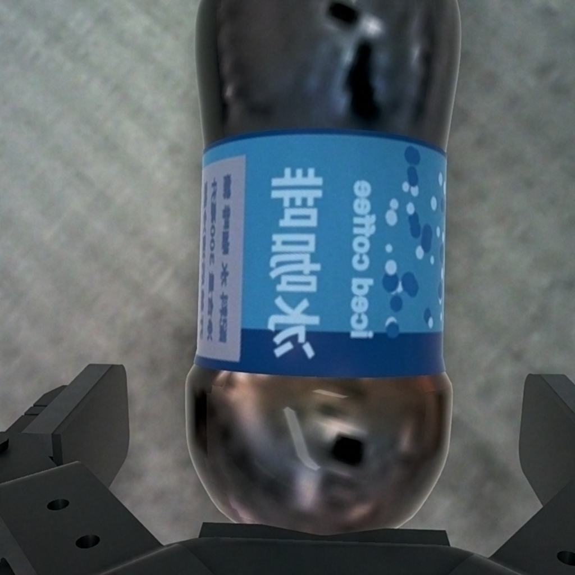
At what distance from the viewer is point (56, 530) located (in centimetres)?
7.3

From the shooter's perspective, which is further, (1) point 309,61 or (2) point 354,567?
(1) point 309,61

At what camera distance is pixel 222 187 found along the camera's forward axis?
130 mm

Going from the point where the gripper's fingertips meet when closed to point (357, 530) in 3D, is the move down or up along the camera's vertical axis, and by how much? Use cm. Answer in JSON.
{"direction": "down", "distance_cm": 1.9}

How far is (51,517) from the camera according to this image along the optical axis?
76mm

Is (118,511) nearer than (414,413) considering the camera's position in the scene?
Yes

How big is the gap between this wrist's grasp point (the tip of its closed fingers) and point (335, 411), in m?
0.035

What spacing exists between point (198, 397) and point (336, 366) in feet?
0.094

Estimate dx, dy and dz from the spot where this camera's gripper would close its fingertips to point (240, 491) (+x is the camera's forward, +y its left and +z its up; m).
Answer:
(-0.029, 0.016, -0.012)

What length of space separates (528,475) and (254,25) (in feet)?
0.341

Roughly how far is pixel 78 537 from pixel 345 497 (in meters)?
0.058

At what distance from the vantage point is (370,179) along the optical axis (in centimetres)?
12.1

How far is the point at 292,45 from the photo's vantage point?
120 millimetres

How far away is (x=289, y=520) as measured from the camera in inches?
4.80

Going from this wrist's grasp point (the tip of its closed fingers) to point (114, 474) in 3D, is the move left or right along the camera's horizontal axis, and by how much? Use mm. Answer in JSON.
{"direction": "left", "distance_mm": 43}

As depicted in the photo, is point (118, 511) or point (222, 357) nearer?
point (118, 511)

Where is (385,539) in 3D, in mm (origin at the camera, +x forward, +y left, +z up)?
(84, -12, -31)

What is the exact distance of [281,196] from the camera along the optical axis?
122 mm

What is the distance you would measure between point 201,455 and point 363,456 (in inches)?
1.25

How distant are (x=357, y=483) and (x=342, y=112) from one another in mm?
65

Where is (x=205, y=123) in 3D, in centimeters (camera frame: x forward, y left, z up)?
(13.7, 1.7, 3.3)

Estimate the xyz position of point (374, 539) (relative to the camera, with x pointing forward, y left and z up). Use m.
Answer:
(0.084, -0.011, -0.031)

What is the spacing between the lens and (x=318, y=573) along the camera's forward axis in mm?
76

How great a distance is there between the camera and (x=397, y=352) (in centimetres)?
12.3
